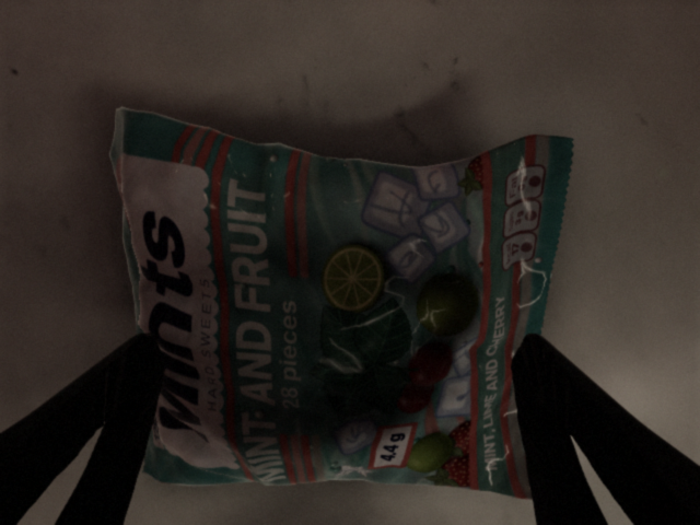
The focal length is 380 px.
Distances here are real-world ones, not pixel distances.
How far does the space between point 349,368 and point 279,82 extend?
108 mm

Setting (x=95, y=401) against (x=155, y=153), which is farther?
(x=155, y=153)

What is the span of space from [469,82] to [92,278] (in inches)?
6.46

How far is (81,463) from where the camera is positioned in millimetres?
156

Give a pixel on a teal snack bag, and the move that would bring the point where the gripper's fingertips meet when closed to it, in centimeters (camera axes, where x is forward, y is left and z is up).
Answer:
(416, 269), offset (0.7, -2.3, 2.2)

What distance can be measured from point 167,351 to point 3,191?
0.329 ft

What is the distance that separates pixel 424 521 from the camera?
160 millimetres

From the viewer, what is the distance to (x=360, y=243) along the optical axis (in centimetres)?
10.6

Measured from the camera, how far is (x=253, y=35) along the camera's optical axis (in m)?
0.144

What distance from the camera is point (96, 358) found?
153mm

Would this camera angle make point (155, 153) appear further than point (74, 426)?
Yes

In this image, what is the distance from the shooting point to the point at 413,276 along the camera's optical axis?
110 millimetres

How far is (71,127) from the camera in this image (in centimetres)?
14.6

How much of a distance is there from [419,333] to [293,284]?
0.041 meters

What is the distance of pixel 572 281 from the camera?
0.153 meters

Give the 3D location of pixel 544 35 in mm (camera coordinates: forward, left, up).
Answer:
(146, -74, 86)

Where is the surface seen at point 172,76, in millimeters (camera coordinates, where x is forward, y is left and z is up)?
(145, 67, 70)

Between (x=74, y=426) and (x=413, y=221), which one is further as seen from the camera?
(x=413, y=221)
